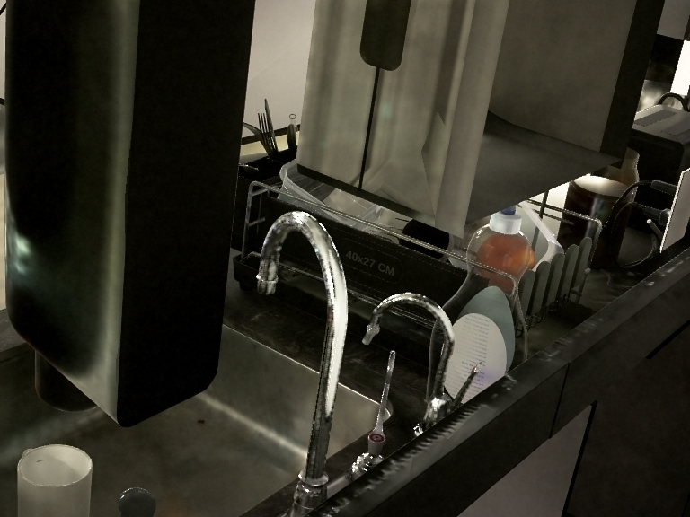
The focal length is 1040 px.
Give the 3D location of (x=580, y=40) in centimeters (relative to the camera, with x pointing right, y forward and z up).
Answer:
(25.6, 112.8, 23.6)

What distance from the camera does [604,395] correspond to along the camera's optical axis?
2232 millimetres

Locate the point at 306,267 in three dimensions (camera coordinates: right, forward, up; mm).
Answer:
(-51, 1379, -11)

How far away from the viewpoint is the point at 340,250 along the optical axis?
134.2 cm

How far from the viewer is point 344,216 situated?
1.32 metres

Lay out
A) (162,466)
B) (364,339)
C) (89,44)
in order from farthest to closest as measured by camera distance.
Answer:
(162,466)
(364,339)
(89,44)

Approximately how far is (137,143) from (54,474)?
0.75 metres

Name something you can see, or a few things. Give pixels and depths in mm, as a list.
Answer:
- faucet spout [329,381]: 920 mm
- faucet handle [379,440]: 1046 mm
- curved faucet [438,401]: 1161 mm

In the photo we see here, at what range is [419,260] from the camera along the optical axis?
128.0cm

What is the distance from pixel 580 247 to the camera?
135.7 cm

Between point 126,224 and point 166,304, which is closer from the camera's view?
point 126,224

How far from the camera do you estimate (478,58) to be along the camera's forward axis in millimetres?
831

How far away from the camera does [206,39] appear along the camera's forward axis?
538mm

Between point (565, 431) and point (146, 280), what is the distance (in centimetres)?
91.8

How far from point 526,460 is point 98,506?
0.57 metres

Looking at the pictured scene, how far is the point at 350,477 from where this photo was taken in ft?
3.47

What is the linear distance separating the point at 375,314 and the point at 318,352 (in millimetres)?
192

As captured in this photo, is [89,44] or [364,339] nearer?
[89,44]
